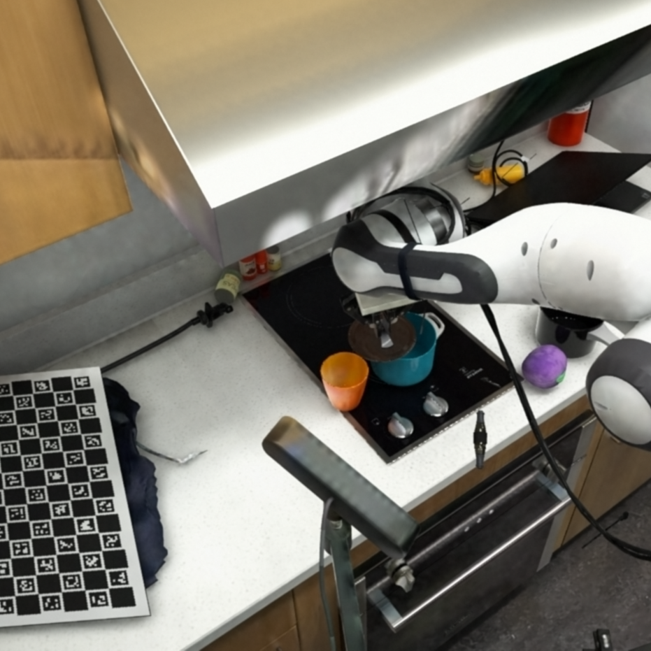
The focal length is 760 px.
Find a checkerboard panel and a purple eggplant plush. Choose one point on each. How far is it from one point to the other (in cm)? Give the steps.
Checkerboard panel: at (35, 487), depth: about 113.1 cm
Purple eggplant plush: at (543, 370), depth: about 126.1 cm
Gap in the image plane: about 81.7 cm
Depth gap = 126.1 - 113.1 = 13.0 cm
Distance = sqrt(gap in the image plane^2 + depth gap^2) = sqrt(81.7^2 + 13.0^2) = 82.7 cm
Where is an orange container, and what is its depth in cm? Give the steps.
Position in the image: (352, 367)
Edge pixels: (339, 352), (354, 408)
Apparent size = sqrt((354 - 339)^2 + (408 - 352)^2) = 58 px
Physical size: about 9.9 cm
Depth = focal length * physical size / apparent size = 760 * 9.9 / 58 = 129.7 cm
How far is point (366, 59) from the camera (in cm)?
74.6
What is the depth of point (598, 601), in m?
1.926
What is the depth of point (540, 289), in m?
0.760
